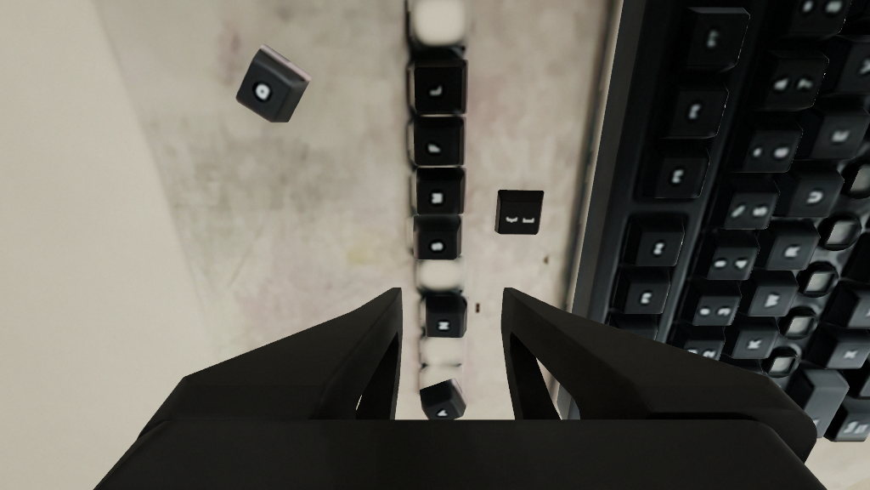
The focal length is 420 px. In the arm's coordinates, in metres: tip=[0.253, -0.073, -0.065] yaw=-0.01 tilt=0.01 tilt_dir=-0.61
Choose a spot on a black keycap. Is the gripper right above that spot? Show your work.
Black keycap: at (527, 208)
Going straight down, the gripper lands at: (448, 258)
Gap right in the picture ≈ 0.029 m
Gap up in the picture ≈ 0.018 m
Picture right, in the arm's axes = (cos(yaw), sin(yaw)) = (cos(-0.01), sin(-0.01)) = (1.000, -0.010)
Picture up, in the arm's axes = (-sin(yaw), cos(yaw)) = (0.010, 1.000)
Move = gap right · picture right + gap up · picture up = 0.029 · (1.000, -0.010) + 0.018 · (0.010, 1.000) = (0.029, 0.018) m
New position = tip + move = (0.253, -0.073) + (0.029, 0.018) = (0.282, -0.055) m
Length of the move = √(0.029² + 0.018²) = 0.034 m
Lined up (within 0.02 m)? 0.034 ≥ 0.02, so no
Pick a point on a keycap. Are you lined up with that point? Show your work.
Keycap: at (449, 404)
Going straight down, the gripper lands at: (448, 258)
Gap right in the picture ≈ 0.002 m
Gap up in the picture ≈ -0.073 m
Picture right, in the arm's axes = (cos(yaw), sin(yaw)) = (cos(-0.01), sin(-0.01)) = (1.000, -0.010)
Picture up, in the arm's axes = (-sin(yaw), cos(yaw)) = (0.010, 1.000)
Move = gap right · picture right + gap up · picture up = 0.002 · (1.000, -0.010) + (-0.073) · (0.010, 1.000) = (0.001, -0.073) m
New position = tip + move = (0.253, -0.073) + (0.001, -0.073) = (0.254, -0.146) m
Length of the move = √(0.001² + (-0.073)²) = 0.073 m
Lined up (within 0.02 m)? 0.073 ≥ 0.02, so no
